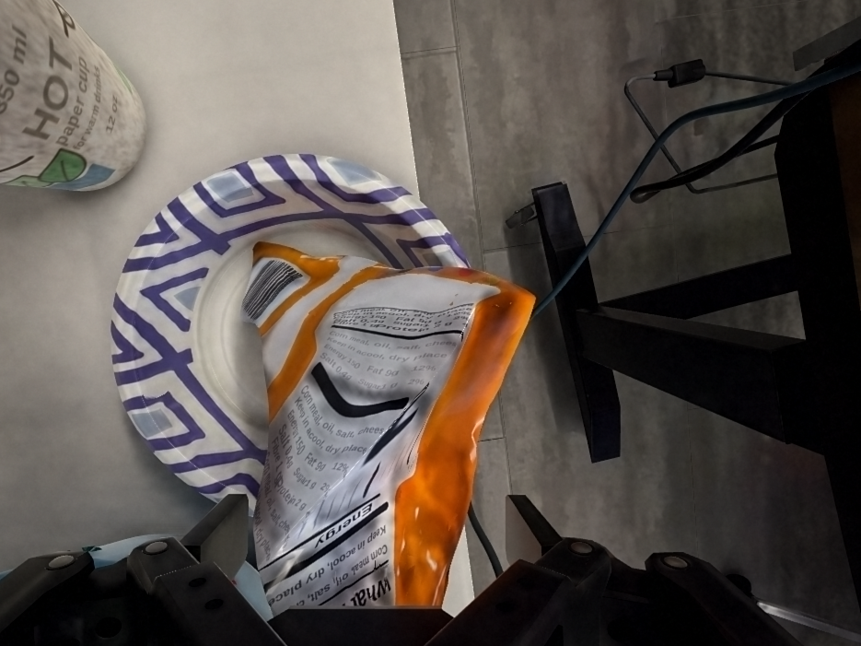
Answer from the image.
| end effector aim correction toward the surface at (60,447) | 6.1 inches to the left, then 0.3 inches up |
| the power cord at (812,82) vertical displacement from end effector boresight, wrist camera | 9.4 inches up |
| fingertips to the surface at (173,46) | 8.5 inches |
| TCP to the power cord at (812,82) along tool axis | 5.8 inches |
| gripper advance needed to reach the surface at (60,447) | 2.3 inches |
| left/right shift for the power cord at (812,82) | 11.9 inches to the right |
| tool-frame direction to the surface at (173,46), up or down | up |
